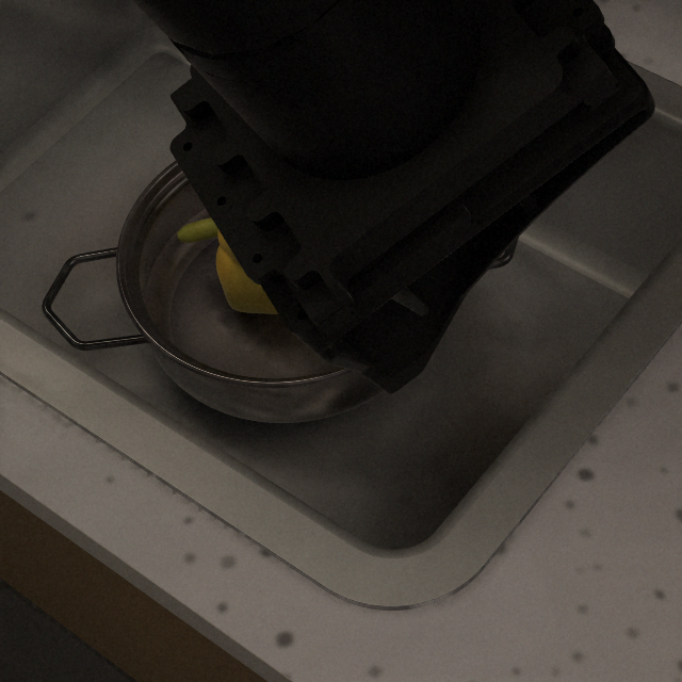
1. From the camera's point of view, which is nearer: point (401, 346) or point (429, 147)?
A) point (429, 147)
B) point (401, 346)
A
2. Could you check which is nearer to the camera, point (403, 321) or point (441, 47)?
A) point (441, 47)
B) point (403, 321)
A
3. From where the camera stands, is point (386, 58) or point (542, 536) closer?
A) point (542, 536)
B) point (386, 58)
B
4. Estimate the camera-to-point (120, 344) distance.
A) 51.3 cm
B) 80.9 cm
A
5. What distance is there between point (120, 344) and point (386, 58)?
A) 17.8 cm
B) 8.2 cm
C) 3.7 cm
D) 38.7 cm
A
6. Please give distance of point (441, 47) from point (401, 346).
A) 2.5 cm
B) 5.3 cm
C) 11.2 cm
C
